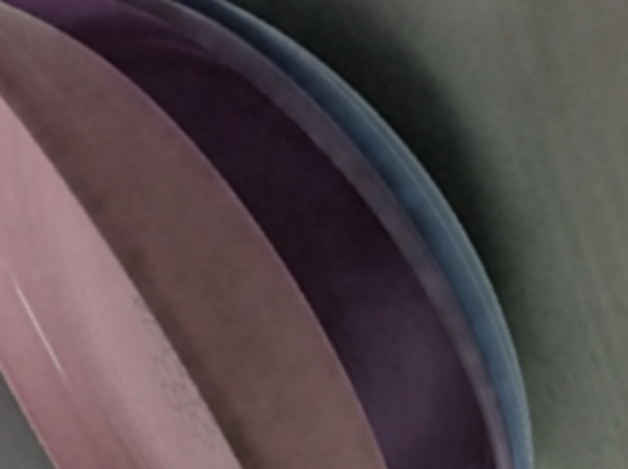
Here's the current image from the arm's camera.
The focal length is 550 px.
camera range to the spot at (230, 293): 3 inches
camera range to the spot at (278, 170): 5 inches
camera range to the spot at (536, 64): 4 inches
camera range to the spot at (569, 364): 4 inches
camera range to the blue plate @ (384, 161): 3 inches
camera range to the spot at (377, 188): 3 inches
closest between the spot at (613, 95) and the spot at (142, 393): The spot at (613, 95)
